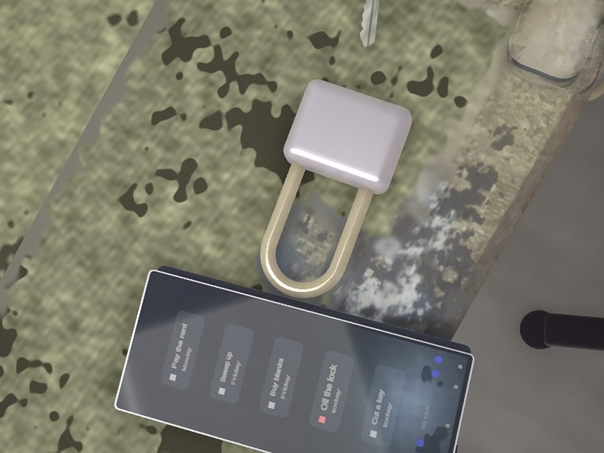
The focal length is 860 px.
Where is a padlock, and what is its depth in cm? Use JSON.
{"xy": [366, 151], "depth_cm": 44.2}
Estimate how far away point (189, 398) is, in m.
0.433
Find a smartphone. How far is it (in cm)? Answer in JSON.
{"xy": [242, 368], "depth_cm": 43.3}
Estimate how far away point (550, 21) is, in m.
0.458
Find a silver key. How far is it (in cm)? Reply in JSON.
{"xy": [371, 16], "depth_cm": 47.3}
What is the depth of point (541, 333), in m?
1.283
